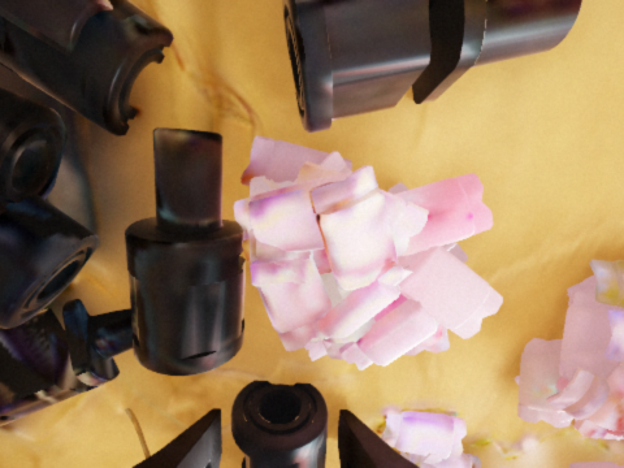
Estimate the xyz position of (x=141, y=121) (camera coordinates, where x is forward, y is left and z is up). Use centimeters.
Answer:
(7.1, 4.2, 2.8)

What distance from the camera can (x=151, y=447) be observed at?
9.5 cm

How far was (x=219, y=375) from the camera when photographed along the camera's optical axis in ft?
0.31

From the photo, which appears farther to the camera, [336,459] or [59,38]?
[336,459]

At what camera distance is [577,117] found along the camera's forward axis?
0.272ft

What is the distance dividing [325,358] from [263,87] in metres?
0.08

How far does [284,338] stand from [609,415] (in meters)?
0.08

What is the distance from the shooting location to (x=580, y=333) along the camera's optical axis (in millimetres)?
91

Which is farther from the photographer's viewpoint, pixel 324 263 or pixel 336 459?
pixel 336 459

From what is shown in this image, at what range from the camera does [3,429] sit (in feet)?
0.28

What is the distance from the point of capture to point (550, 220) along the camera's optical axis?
0.293 ft

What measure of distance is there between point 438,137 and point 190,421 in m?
0.11

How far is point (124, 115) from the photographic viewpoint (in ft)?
0.22

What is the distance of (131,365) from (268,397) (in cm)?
4.3

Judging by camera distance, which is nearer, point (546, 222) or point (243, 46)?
point (243, 46)

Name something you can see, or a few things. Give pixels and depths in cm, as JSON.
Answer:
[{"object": "black stepped cylinder", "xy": [196, 243], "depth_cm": 5.9}]

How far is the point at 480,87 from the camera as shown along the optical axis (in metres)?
0.08

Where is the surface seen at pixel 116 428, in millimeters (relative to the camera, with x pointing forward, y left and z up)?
(91, 62, -61)
